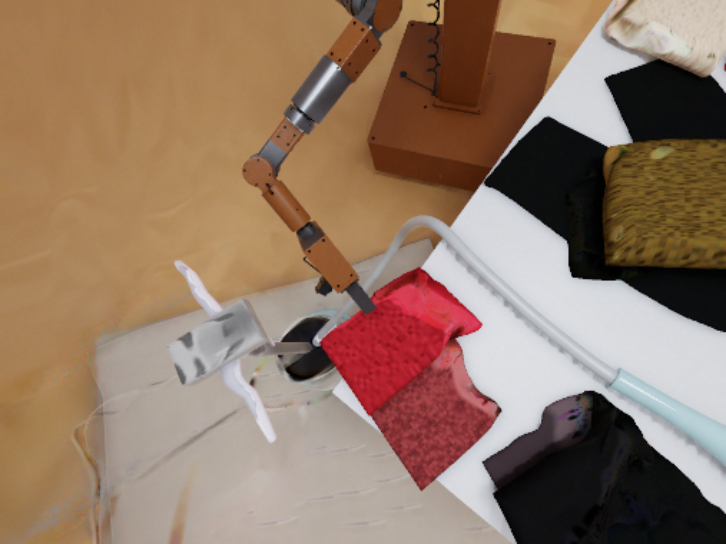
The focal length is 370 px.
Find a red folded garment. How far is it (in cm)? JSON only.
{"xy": [383, 364], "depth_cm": 64.3}
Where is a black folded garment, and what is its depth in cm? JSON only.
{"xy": [630, 534], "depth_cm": 49.9}
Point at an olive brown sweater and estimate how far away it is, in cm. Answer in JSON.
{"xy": [650, 205], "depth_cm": 57.1}
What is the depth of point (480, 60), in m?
1.099
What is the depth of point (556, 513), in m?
0.502
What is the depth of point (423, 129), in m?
1.318
